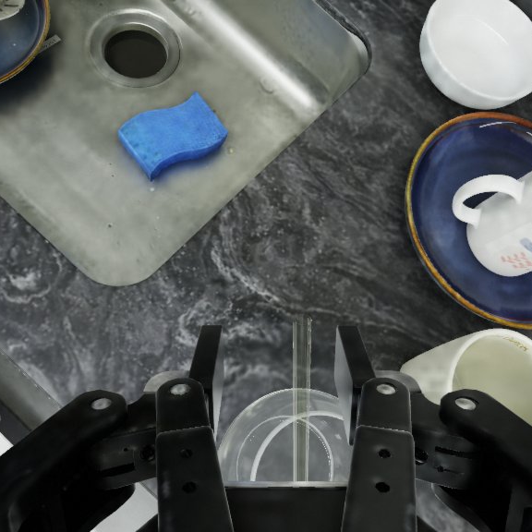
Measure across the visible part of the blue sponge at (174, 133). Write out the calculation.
Physical span ≈ 11.7 cm
Endpoints: (130, 155), (215, 114)
Span in the image = √((215 − 130)² + (155 − 114)²) = 94 px
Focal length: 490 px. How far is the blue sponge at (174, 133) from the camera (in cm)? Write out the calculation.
Depth = focal length × physical span ÷ span in the image = 490 × 11.7 ÷ 94 = 61.0 cm
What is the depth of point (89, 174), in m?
0.592
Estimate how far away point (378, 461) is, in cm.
9.4
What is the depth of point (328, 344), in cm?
44.4
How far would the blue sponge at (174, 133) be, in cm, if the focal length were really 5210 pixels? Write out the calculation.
Depth = focal length × physical span ÷ span in the image = 5210 × 11.7 ÷ 94 = 648.5 cm
